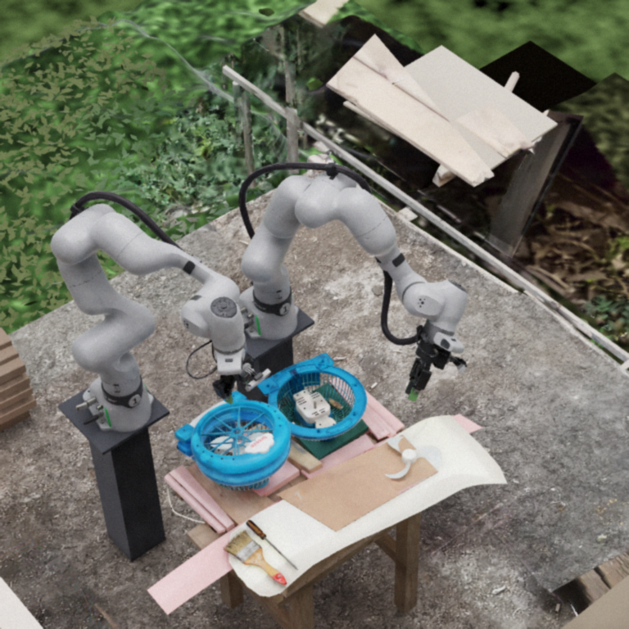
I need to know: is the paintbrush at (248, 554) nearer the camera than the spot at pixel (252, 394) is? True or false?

true

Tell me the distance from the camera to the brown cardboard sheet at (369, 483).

4.42 m

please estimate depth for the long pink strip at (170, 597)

4.25 m

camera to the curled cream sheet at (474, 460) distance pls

4.53 m

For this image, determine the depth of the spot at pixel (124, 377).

4.43 m

